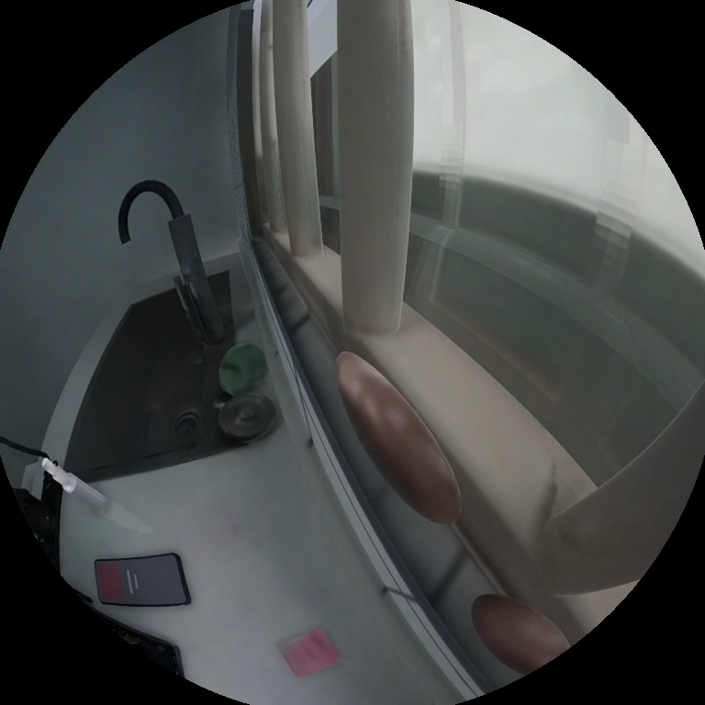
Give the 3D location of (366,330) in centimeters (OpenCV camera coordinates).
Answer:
(0.5, -0.8, 9.0)

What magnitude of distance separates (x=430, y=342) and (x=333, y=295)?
55 mm

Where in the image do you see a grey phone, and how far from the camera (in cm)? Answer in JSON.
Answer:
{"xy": [162, 567], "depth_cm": 14.6}

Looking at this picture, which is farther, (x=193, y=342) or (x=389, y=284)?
(x=193, y=342)

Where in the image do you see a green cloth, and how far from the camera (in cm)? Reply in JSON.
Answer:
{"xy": [235, 374], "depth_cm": 35.8}

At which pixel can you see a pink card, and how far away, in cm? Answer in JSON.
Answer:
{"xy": [318, 634], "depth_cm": 12.4}

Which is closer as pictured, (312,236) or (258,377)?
(312,236)

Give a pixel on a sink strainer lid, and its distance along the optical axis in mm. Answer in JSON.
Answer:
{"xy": [251, 411], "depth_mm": 329}

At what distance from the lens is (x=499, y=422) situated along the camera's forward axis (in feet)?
0.206

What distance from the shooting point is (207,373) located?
15.66 inches

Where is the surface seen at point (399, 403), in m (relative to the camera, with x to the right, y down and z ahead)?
(0.012, 0.013, 0.061)

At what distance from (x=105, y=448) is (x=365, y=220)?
0.657m

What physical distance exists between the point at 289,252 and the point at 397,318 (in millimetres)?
129

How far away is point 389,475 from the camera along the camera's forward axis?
64 millimetres

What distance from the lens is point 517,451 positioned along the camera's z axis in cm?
5.5

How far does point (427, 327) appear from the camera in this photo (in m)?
0.100

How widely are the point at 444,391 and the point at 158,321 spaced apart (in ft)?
3.320

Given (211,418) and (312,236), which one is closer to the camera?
(312,236)

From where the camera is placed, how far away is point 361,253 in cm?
7.3

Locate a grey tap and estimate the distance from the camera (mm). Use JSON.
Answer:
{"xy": [206, 304], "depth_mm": 404}

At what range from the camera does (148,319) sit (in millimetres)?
716

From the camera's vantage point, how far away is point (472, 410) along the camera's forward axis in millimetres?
67
